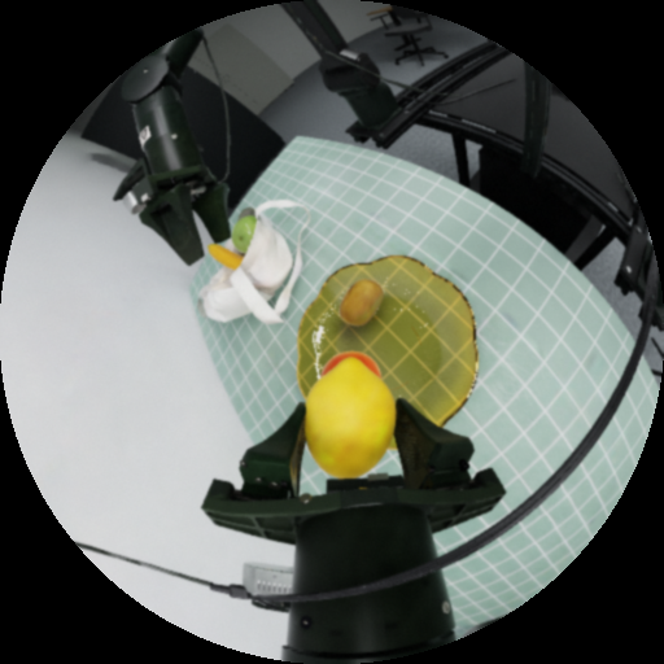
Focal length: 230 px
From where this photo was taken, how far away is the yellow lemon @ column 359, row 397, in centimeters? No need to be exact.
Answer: Roughly 13cm.
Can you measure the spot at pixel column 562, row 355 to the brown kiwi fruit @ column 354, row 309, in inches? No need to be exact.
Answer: They're about 11in apart.
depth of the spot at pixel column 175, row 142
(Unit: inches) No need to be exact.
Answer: Roughly 5in from the viewpoint.
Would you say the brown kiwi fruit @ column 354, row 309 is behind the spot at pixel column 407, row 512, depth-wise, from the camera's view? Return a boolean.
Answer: true
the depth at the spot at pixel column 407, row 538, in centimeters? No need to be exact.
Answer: 5cm, roughly.
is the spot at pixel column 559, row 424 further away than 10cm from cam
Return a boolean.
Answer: true
